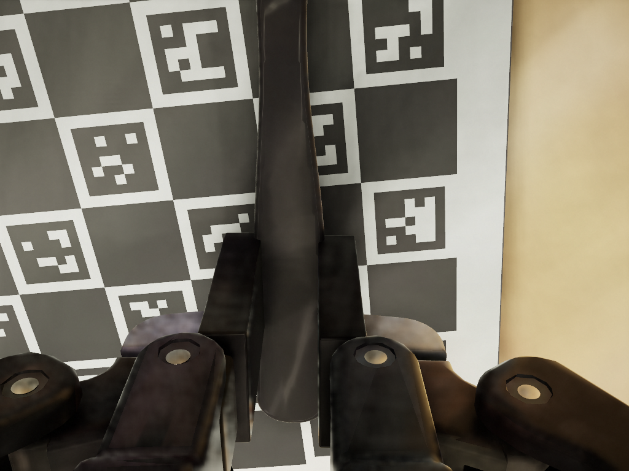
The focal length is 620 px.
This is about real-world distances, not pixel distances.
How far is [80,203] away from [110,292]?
23 mm

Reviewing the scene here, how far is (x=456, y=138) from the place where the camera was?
126 mm

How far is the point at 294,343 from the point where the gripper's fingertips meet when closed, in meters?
0.014

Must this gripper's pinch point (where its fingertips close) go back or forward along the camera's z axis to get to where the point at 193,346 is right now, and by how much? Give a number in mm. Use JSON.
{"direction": "back", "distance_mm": 45}

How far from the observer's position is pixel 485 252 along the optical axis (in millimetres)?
138

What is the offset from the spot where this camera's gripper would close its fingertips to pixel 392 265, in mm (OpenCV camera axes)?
(22, -2, 11)

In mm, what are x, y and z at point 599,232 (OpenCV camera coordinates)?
(66, -1, 145)

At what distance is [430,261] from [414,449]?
0.075 m

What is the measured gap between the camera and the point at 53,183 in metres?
0.131

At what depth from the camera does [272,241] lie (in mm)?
121

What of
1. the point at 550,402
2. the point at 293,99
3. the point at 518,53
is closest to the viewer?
the point at 550,402

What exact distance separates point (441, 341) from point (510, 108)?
0.061 metres

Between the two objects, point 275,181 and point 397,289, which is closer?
point 275,181

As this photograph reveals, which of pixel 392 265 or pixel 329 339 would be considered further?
pixel 392 265

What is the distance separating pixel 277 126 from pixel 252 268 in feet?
0.083

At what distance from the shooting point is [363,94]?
122 millimetres

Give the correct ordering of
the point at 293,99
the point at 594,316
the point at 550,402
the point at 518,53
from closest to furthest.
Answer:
the point at 550,402 → the point at 293,99 → the point at 518,53 → the point at 594,316

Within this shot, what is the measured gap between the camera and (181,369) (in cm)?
7.8

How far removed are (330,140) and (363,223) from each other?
0.020 meters

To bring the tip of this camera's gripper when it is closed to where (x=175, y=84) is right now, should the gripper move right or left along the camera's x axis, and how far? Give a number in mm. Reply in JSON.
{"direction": "left", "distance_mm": 22}

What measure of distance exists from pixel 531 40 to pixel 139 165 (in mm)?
84

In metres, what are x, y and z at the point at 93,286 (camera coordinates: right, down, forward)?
(-0.050, 0.012, 0.142)

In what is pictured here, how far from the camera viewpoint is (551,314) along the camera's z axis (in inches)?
6.12

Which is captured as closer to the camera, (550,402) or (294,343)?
(550,402)

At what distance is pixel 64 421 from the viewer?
76mm

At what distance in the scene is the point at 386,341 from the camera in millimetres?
85

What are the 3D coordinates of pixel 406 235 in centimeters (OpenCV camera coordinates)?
(2.0, 0.0, 13.6)
